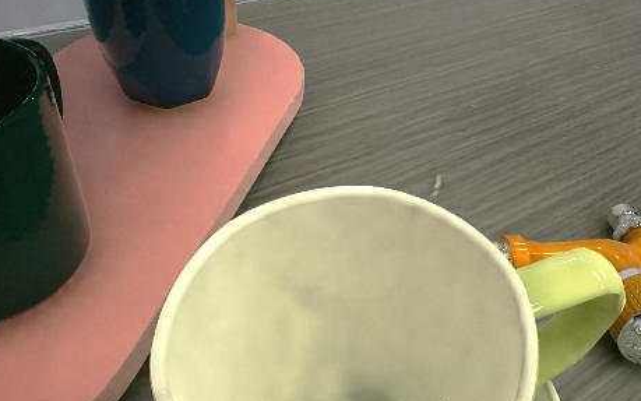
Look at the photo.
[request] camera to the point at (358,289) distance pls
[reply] 6.7 inches.
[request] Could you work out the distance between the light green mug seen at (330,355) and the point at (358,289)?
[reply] 1.6 inches.
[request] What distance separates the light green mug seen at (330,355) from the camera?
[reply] 7.7 inches.
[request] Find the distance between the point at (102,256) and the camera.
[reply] 9.7 inches.
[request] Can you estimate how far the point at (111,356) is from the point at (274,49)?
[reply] 10.9 inches.
